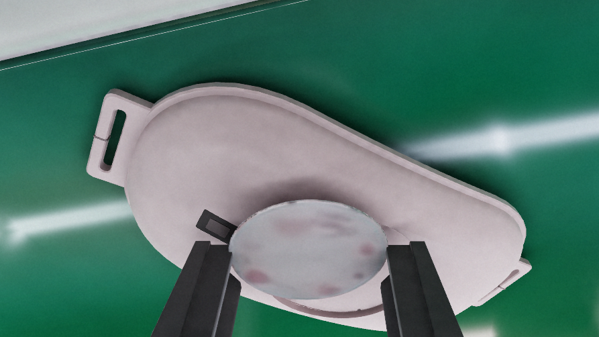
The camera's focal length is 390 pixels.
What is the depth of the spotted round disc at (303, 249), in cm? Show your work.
Physical span ~ 4.9 cm
Opposite edges: (228, 249), (386, 249)
Apparent span = 386 - 228 = 158 px
Distance from the camera = focal length * physical span / apparent span = 390 * 4.9 / 158 = 12.1 cm
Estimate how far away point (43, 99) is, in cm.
13.5
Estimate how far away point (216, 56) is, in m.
0.128
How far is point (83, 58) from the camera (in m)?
0.127
